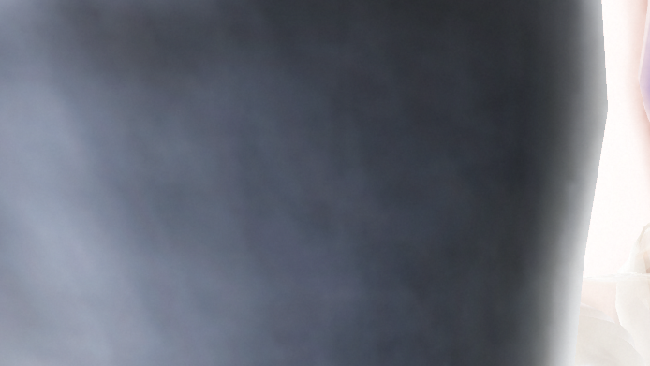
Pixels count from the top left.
(1) Distance of the point at (213, 43) from the lens? Give it in cm. Just the number.
Solution: 2.8
(2) Distance of the point at (605, 225) from the lens? Give it in cm. Just the number.
Solution: 22.6
(3) Distance of the point at (482, 117) from the lens? Give it in cm. Just the number.
Solution: 3.5
(4) Distance of the point at (450, 33) from the lens? Give it in cm. Just the number.
Solution: 3.3
(5) Distance of the point at (500, 355) from the lens? Give it in cm. Just the number.
Solution: 4.4
(6) Distance of the point at (23, 159) from the lens? Give it in cm. Just the number.
Solution: 2.9
(7) The point at (461, 59) is how far from the camera? Give it in cm. Just the number.
Solution: 3.4
